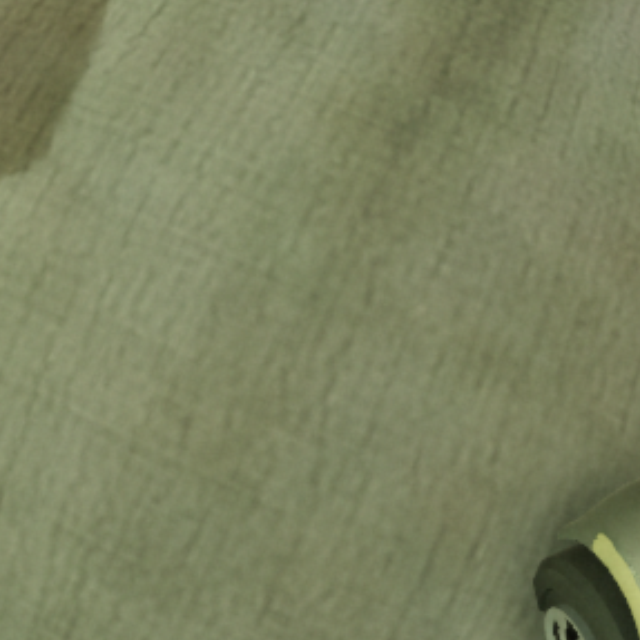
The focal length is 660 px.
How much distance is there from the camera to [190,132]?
9.5 cm

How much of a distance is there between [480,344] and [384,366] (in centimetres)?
1.4

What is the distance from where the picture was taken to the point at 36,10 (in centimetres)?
9.8

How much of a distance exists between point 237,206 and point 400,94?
0.105ft

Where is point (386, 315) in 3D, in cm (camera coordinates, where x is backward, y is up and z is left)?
(-9.1, 0.1, -0.9)

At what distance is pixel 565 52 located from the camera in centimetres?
10.5

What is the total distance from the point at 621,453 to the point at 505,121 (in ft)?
0.179

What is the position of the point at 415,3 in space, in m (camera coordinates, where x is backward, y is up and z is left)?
(-0.104, 0.055, -0.017)

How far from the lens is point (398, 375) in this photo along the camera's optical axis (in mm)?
89

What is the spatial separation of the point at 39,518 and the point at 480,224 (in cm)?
7.7

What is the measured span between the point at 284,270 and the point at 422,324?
0.068 ft

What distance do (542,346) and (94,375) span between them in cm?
6.4

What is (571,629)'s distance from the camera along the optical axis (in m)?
0.073

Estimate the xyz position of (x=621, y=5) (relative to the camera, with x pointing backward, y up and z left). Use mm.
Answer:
(-110, 61, -60)

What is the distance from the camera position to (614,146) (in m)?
0.102

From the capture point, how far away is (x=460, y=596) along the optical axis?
8.3cm

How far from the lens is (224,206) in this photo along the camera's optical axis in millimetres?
93

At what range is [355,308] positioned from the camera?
9.1cm
